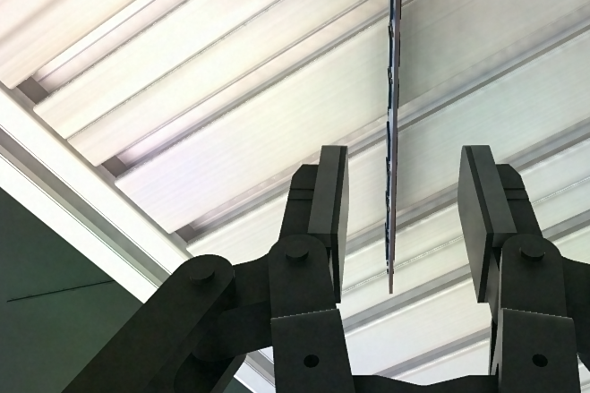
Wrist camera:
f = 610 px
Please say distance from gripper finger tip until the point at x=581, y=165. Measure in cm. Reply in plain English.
9.5 cm.
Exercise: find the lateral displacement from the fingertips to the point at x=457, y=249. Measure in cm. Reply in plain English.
Roughly 2.6 cm to the right for the point at x=457, y=249.
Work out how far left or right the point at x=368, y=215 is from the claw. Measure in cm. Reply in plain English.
Estimate: 1.1 cm to the left.
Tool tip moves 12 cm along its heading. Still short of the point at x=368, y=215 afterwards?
no
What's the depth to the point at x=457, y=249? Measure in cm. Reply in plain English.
That's 25.2 cm.
